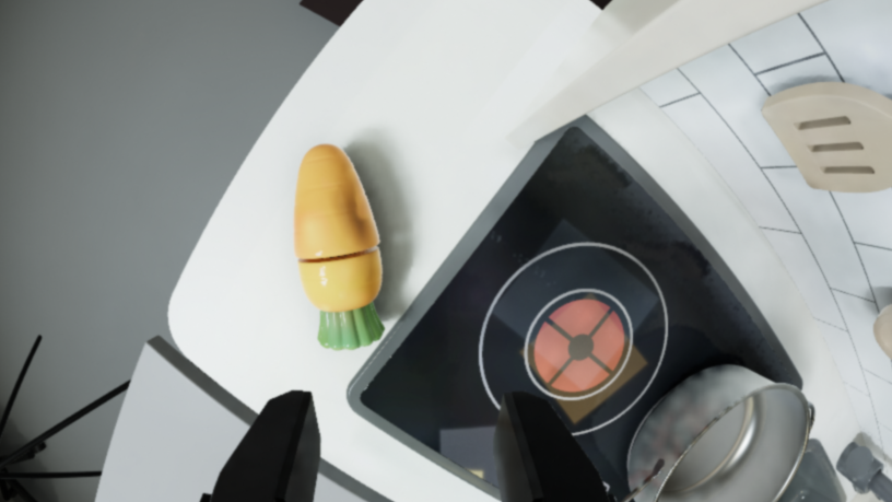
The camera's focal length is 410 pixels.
what's the forward distance to the orange toy carrot from the fingertips along the gripper's pointing direction
Roughly 70 mm.
Sideways adjustment for the silver pot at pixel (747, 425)?
232 mm to the right.
How far must the arm move sideways so the gripper is aligned with the orange toy carrot?
29 mm to the left.
How do I reposition the tool tip sideways and up or down so it's aimed at the spot at pixel (679, 199)?
144 mm to the right; 38 mm up.
On which side, left or right, of the fingers is the spot at pixel (515, 314)?
Right.
Q: in the gripper's frame, how should the end effector translate to align with the spot at pixel (555, 213)?
70 mm to the right; 27 mm up.
Still short of the silver pot after the jaws advance 20 mm straight ahead? Write 1 for yes and 0 for no.
1
